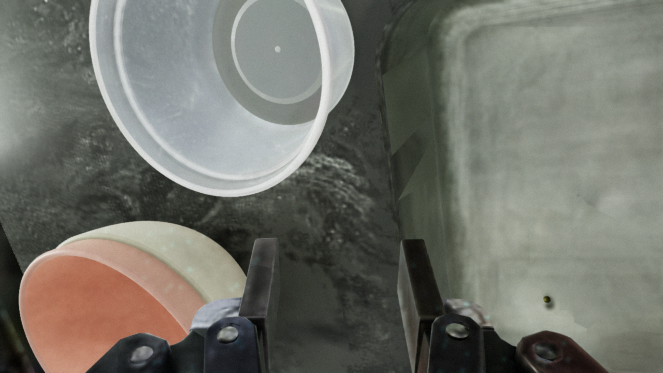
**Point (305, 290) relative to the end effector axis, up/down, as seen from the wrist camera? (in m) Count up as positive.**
-0.118

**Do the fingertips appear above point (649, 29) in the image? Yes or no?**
No

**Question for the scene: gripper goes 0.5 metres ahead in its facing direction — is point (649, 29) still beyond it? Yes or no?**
No

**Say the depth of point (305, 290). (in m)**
0.323

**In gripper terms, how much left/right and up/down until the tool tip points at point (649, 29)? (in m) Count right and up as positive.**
0.214, 0.043

